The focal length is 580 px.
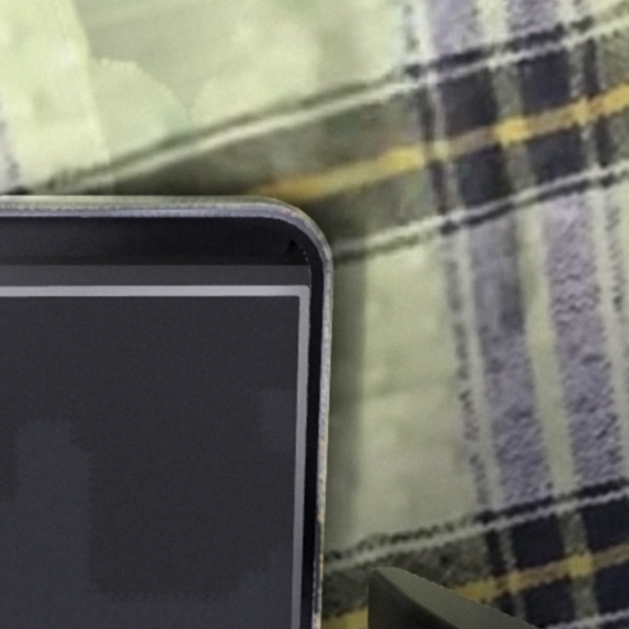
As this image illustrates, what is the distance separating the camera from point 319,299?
0.073 m

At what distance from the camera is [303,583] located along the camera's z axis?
0.083 metres

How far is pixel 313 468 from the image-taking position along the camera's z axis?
0.078 m

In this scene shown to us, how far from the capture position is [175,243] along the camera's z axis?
2.62 inches

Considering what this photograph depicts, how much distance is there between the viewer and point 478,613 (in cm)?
7.3

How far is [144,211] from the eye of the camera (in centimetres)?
6.5

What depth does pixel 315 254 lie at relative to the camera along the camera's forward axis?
0.071 m

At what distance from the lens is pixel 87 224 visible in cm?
6.3
